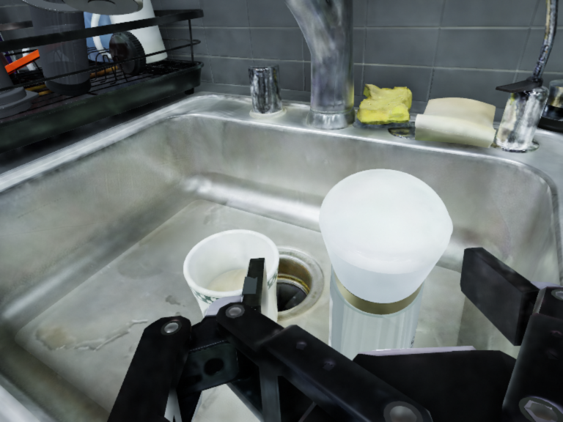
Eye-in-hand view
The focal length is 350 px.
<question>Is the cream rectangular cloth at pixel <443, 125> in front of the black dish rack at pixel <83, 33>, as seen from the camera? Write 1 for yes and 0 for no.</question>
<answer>1</answer>
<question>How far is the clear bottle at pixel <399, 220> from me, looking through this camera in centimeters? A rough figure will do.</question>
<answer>Roughly 13 cm</answer>
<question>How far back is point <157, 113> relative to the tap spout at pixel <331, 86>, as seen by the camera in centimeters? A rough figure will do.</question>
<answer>Roughly 12 cm</answer>
